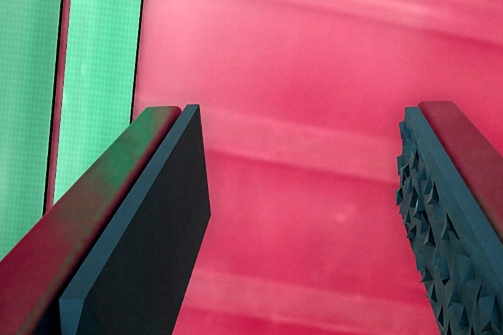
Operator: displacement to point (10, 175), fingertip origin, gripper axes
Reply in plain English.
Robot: Shift 6 cm left, 1 cm down and 3 cm forward.
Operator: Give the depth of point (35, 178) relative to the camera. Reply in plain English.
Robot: Around 13 cm.
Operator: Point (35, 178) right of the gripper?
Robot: no
